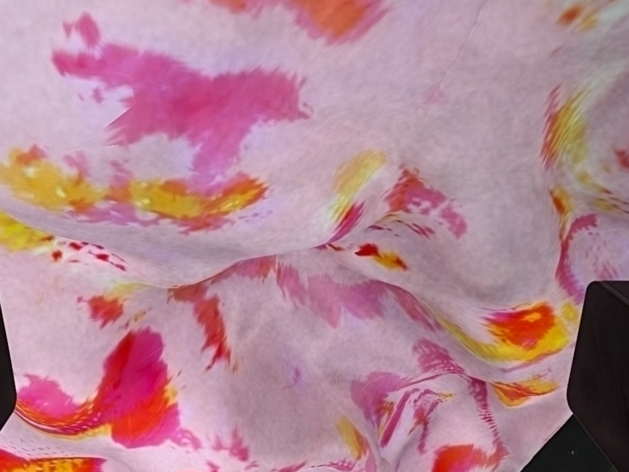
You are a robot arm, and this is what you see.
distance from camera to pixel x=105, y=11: 0.079 metres
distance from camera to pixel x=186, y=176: 0.103 metres
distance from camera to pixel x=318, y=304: 0.203 metres
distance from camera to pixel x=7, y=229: 0.145 metres
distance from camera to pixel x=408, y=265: 0.181 metres
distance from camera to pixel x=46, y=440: 0.177 metres
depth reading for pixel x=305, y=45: 0.097 metres
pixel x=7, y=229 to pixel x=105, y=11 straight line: 0.087 metres
